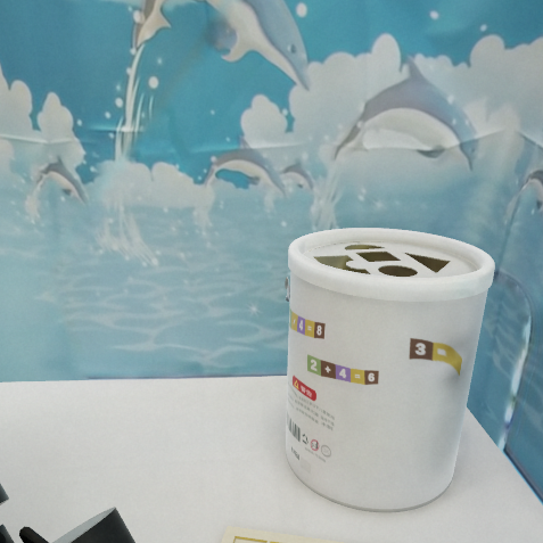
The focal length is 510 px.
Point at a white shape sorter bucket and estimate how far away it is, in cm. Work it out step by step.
Location: (385, 411)
Edges: (287, 388), (466, 404)
Size in pixels = sqrt((466 - 287)^2 + (404 - 388)^2) = 180 px
Real size: about 16.2 cm
Depth = focal length * real size / size in pixels = 510 * 16.2 / 180 = 45.9 cm
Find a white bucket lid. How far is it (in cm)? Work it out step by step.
Location: (478, 266)
Edges: (288, 257), (493, 272)
Size in pixels = sqrt((493 - 288)^2 + (272 - 257)^2) = 206 px
Real size: about 16.6 cm
Depth = focal length * real size / size in pixels = 510 * 16.6 / 206 = 41.1 cm
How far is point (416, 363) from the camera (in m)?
0.406
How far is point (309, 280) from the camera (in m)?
0.416
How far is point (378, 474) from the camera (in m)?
0.449
